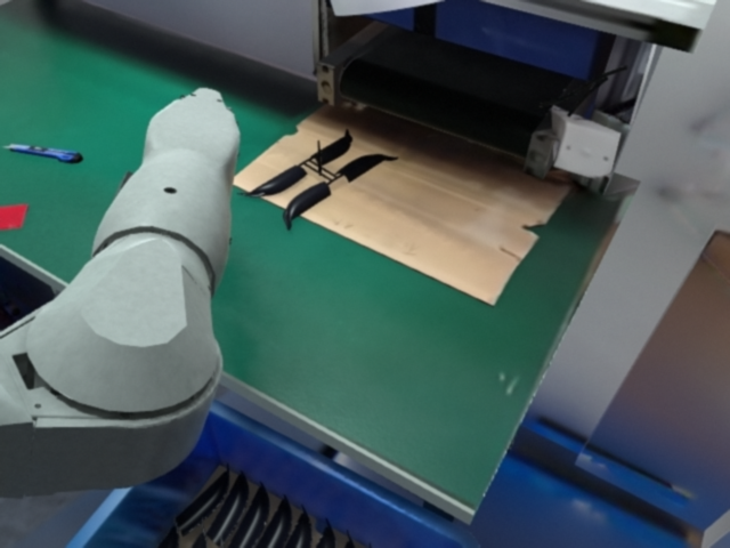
Q1. Which is farther away in this picture, the attached moulding at (313, 200) or the spot at (76, 418)?
A1. The attached moulding at (313, 200).

Q2. Where along the depth axis is the spot at (41, 362), counting from the camera? Spell it out.
A2. Three hundred twenty-one millimetres.

Q3. How far off is the black curved shell at (260, 515) from whoever took this picture? Spell it out.
A3. Eight hundred forty-five millimetres.

Q4. If I'm looking through this camera, how far away is the spot at (257, 492)? Spell it out.
A4. Eight hundred fifty-seven millimetres.

Q5. Check if the spot at (380, 7) is closer to camera than the spot at (326, 161). Answer yes or no.
A5. Yes.

Q6. Distance from camera to the blue utility knife at (66, 158): does it exceed 2100 millimetres? Answer yes or no.
A6. No.

Q7. Say the depth of the spot at (291, 137). Spell it out.
A7. One thousand ninety-eight millimetres.

Q8. Compute the depth of the spot at (376, 240) in camera coordinates. Spell it out.
A8. Nine hundred seventeen millimetres.

